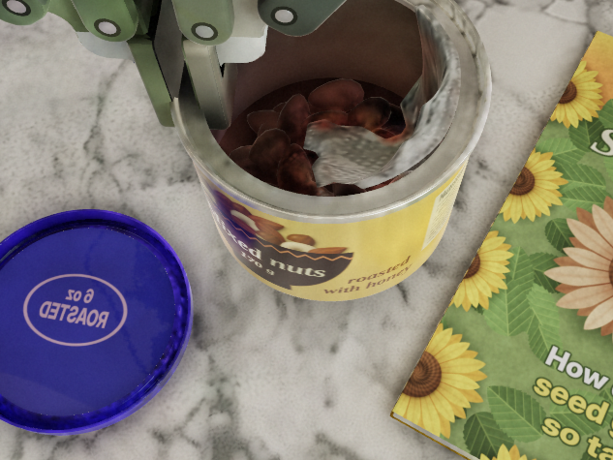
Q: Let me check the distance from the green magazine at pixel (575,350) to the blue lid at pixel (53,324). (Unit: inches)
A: 7.4 inches
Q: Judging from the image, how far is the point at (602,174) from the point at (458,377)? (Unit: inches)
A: 4.0 inches
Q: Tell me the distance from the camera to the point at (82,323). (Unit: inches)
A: 10.3 inches
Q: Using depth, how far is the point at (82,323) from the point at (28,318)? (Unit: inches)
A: 0.8 inches
